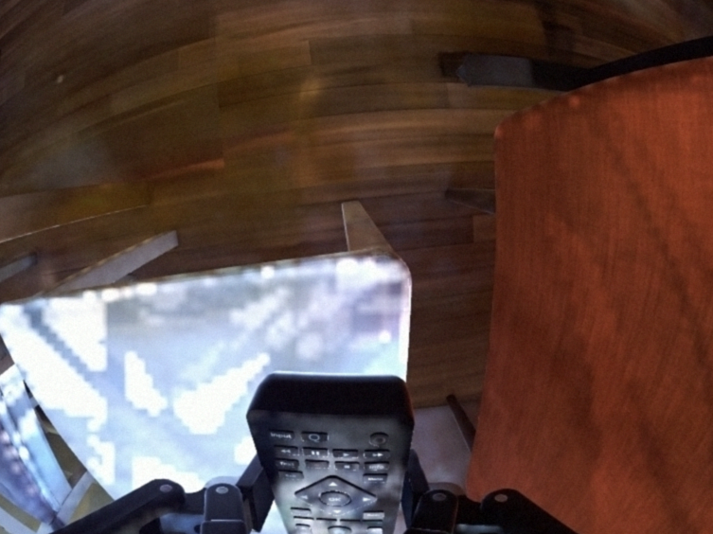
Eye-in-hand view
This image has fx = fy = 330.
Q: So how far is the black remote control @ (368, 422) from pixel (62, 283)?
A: 427 mm
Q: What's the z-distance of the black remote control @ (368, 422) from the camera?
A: 93 mm
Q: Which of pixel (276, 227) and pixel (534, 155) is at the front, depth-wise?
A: Pixel (534, 155)
